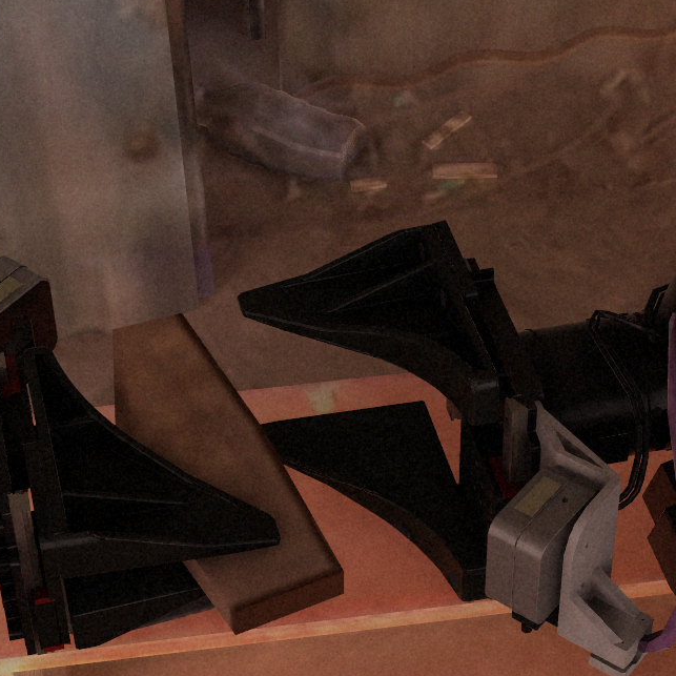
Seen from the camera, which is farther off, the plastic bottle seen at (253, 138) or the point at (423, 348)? the plastic bottle seen at (253, 138)
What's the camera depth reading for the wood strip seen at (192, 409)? about 76.2 centimetres
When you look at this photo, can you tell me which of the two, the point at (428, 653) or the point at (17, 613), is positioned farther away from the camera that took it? the point at (428, 653)
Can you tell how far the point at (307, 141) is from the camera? about 119.1 centimetres
